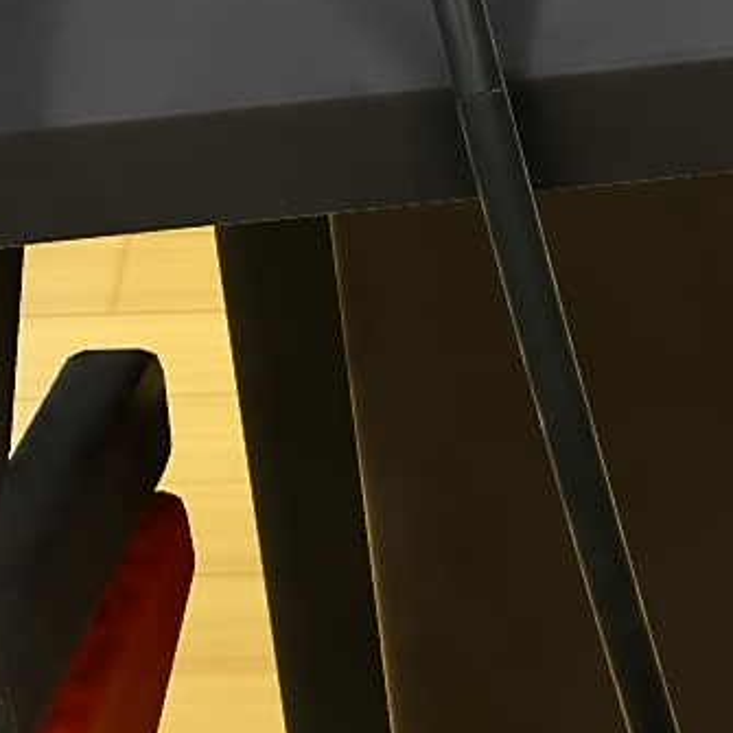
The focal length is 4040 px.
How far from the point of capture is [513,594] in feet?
1.839

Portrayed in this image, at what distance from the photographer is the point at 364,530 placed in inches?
43.42

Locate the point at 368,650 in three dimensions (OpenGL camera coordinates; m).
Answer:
(0.001, -0.079, -1.130)

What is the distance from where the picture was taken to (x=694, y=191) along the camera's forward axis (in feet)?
1.705

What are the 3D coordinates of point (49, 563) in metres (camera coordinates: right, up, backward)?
(-0.039, -0.024, -0.498)

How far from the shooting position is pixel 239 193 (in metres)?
0.429

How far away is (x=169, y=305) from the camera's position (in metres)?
1.734

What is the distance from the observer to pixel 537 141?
0.426 m

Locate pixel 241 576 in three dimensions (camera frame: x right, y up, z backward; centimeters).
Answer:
(-4.9, -8.2, -158.6)

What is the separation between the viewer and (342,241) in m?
0.524

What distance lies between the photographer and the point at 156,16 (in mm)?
437

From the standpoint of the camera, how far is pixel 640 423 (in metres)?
0.543

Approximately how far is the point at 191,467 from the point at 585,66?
122.8 cm

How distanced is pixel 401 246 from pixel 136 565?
58 millimetres

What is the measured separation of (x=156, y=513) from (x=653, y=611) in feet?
0.232
